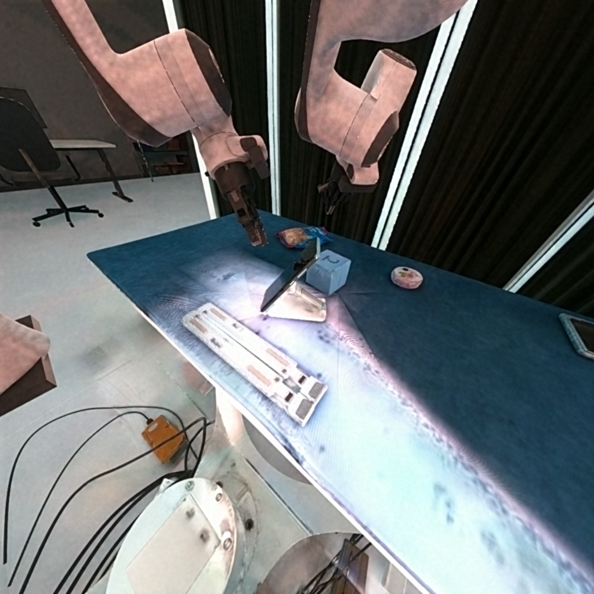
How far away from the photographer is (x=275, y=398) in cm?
26.5

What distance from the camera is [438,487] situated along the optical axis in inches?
8.41

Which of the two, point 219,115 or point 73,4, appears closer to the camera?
point 73,4

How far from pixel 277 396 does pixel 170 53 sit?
1.587 ft

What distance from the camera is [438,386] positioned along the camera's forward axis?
30.2 centimetres

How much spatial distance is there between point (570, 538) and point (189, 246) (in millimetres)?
806

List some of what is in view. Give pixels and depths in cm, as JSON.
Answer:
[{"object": "light blue numbered cube", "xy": [322, 276], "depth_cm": 43.4}, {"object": "phone holder", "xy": [301, 304], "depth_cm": 41.1}, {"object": "folded laptop stand", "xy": [256, 359], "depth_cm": 30.1}, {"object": "snack bag", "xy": [300, 236], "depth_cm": 61.6}, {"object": "black smartphone", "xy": [309, 252], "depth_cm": 32.3}]

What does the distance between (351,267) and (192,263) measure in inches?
16.95

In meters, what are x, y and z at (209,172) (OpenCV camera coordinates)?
(-0.178, -0.254, 0.403)

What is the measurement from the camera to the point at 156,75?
0.896 feet

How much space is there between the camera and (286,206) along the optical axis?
1064 mm

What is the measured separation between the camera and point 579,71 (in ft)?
1.589

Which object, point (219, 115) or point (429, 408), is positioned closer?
point (429, 408)

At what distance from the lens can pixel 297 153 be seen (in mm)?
884

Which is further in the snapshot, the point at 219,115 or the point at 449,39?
the point at 449,39

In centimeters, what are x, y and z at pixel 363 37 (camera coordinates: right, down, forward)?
(6.6, -25.6, 19.5)

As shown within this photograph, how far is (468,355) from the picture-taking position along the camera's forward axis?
1.144 ft

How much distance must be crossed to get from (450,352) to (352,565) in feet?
2.554
